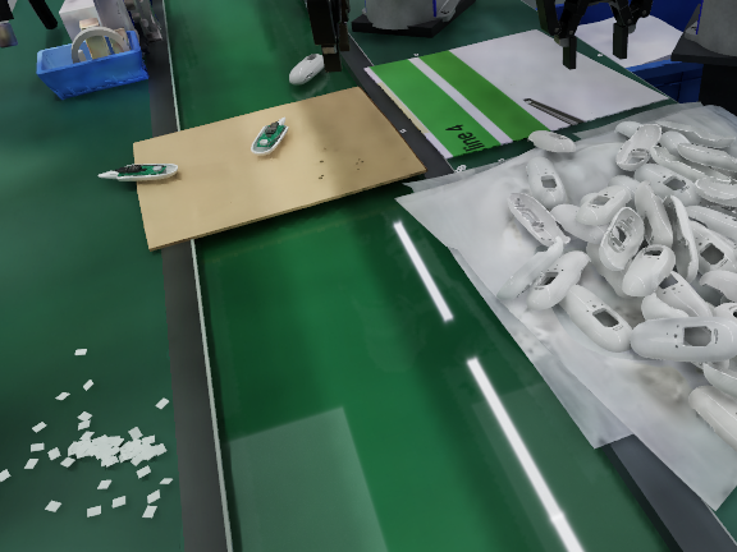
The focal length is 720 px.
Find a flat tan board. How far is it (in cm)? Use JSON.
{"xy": [205, 197], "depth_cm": 92.0}
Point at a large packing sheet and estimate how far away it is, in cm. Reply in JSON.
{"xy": [589, 422], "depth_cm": 57.6}
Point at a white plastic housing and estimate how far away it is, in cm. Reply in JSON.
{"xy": [561, 142], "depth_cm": 87.7}
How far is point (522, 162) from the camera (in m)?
0.900
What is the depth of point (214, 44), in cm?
143.9
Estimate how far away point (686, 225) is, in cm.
70.0
